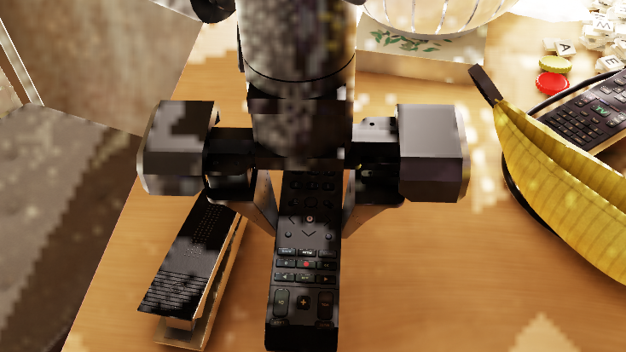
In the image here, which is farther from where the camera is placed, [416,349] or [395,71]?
[395,71]

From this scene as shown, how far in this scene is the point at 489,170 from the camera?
20.05 inches

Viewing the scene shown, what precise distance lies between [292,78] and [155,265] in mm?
242

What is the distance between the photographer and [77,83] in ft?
4.656

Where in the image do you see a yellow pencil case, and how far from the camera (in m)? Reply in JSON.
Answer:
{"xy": [559, 194], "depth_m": 0.430}

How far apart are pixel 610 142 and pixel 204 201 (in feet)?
1.139

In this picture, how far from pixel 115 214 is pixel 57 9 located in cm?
68.5

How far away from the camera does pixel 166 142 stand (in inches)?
12.90

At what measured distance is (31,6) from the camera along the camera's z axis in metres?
1.266

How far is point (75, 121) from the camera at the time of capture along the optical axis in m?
0.935

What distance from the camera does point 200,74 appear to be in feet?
2.005

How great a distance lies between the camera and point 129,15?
1258 millimetres

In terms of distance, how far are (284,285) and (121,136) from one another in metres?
0.626

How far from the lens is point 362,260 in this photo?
1.478ft

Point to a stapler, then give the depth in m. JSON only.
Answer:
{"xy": [206, 254], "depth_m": 0.401}

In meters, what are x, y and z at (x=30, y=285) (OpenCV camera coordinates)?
(-0.353, 0.137, 0.725)

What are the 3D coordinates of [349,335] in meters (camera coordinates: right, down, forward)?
(0.025, 0.112, 0.409)

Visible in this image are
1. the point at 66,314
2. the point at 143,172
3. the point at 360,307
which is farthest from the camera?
the point at 66,314

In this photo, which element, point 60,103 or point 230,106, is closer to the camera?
point 230,106
